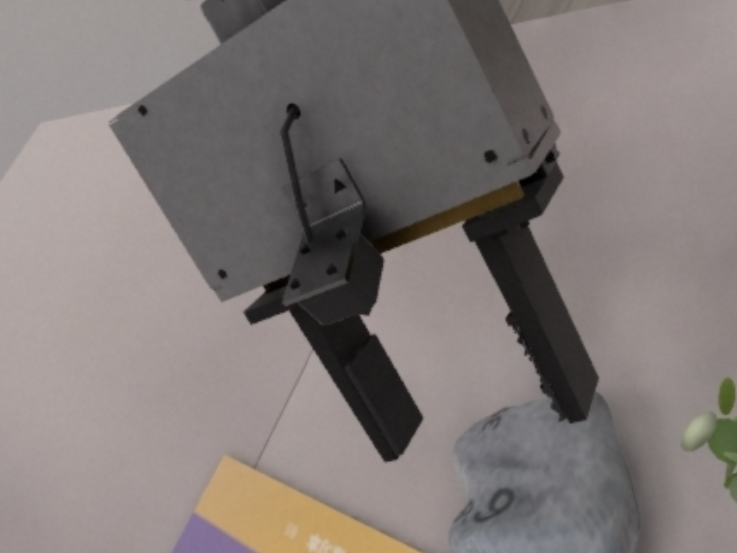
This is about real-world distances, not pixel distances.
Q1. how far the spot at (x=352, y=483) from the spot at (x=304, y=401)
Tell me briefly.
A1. That's roughly 82 millimeters.

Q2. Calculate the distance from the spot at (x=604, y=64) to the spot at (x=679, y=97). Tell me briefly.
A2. 70 millimeters or so.

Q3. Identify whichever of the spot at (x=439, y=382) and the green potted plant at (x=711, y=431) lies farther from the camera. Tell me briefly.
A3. That's the spot at (x=439, y=382).

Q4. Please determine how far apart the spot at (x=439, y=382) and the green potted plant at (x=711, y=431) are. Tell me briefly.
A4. About 223 millimeters, straight-line.

